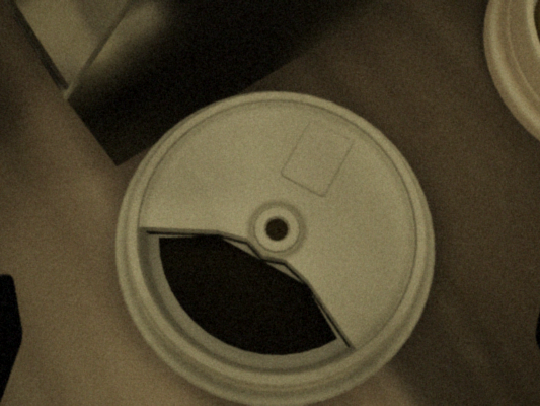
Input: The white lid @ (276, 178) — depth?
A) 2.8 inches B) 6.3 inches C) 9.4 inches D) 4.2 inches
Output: B)
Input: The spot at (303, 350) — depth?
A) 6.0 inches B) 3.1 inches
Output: A)
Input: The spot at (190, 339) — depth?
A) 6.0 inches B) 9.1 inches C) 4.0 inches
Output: A)
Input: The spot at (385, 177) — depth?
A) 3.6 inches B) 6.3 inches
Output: B)
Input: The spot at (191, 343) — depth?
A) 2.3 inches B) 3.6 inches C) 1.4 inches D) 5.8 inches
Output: D)
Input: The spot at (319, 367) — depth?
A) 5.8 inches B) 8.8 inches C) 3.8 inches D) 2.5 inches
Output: A)
